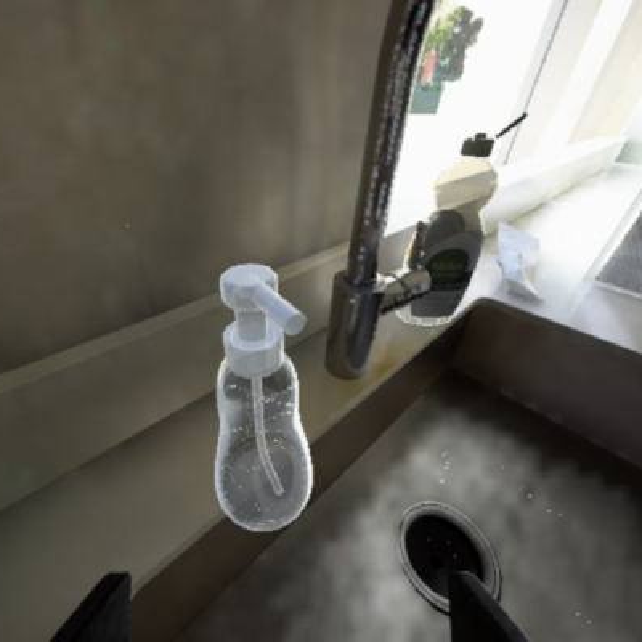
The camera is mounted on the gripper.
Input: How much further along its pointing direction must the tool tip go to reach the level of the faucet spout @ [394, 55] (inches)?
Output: approximately 2.7 in
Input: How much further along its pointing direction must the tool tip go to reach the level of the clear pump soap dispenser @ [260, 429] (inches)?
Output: approximately 2.7 in
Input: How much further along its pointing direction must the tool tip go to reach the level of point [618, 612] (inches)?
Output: approximately 9.2 in
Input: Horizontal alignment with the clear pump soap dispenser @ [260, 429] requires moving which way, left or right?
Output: left
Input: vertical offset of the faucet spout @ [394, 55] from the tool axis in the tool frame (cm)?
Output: 25.4 cm up
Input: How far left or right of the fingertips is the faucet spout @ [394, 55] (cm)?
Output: 6.7 cm right
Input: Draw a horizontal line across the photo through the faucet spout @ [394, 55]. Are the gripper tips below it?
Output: yes
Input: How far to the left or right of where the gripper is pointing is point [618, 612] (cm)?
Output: 33.1 cm right
